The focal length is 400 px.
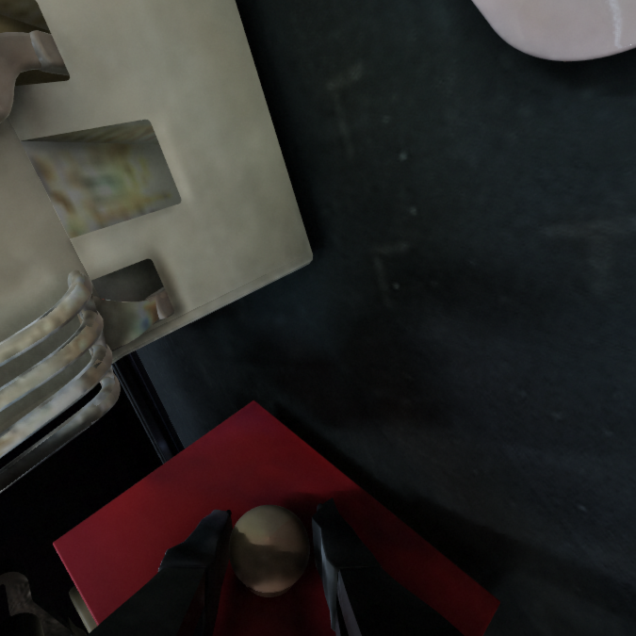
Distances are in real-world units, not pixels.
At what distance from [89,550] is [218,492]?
1.83 inches

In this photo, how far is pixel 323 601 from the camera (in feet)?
0.394

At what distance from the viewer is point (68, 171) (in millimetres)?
80

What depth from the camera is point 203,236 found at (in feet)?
0.323

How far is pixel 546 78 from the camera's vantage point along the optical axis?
0.259 feet

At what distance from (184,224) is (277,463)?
4.08 inches

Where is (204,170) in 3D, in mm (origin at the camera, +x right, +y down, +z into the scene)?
(-30, -35, 99)

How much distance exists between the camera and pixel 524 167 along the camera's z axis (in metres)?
0.086

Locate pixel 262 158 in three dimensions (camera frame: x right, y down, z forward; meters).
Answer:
(-0.018, -0.042, 0.112)

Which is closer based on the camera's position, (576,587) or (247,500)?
(576,587)

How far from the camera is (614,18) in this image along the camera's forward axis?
6.1cm

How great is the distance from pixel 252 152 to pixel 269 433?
0.111 m

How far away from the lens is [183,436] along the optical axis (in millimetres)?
329

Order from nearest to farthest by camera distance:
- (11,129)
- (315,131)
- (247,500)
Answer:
(11,129), (315,131), (247,500)

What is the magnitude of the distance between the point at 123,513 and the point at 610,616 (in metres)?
0.153

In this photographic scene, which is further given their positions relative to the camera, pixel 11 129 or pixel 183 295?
pixel 183 295

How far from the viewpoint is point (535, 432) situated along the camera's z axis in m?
0.108
